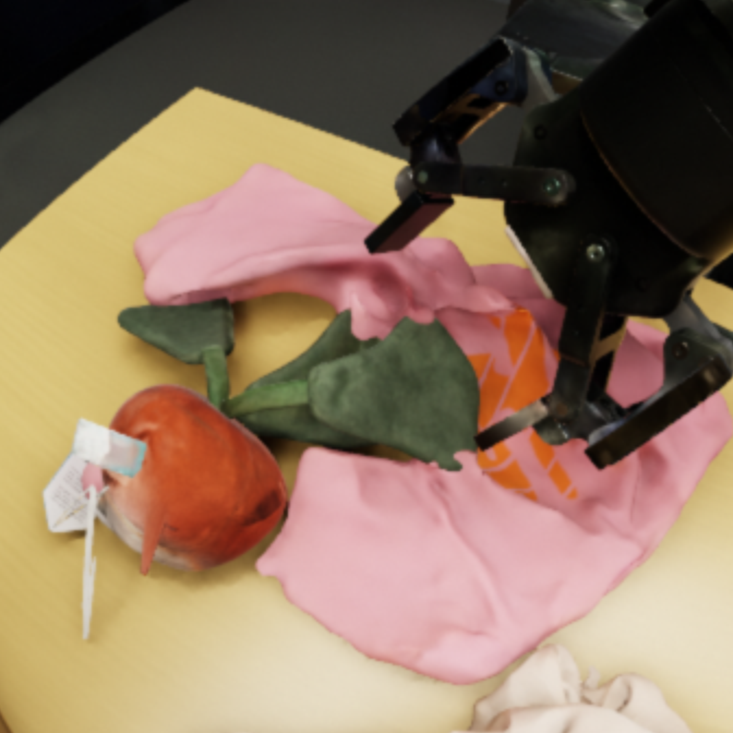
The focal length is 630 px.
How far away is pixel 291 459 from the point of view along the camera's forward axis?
0.314m

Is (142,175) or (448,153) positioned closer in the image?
(448,153)

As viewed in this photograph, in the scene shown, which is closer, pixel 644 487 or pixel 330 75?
pixel 644 487

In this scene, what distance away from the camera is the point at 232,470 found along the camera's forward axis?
240 millimetres

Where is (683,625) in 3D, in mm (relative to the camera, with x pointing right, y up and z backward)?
(145, -131, -263)

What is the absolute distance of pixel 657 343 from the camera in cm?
32.8

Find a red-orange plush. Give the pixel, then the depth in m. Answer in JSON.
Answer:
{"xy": [164, 437], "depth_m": 0.234}

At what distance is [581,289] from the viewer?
7.58 inches

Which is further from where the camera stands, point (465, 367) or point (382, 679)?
point (465, 367)

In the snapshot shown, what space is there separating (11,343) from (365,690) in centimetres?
27.2

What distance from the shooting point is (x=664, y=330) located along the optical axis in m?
0.357

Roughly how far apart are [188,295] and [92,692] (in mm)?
210

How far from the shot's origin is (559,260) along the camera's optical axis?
203mm

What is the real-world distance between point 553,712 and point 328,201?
0.297 m

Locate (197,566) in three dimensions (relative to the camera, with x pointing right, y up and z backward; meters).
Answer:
(-0.071, -0.084, -0.251)

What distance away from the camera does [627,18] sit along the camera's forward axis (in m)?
0.423

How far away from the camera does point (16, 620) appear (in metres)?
0.261

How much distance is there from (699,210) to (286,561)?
8.74 inches
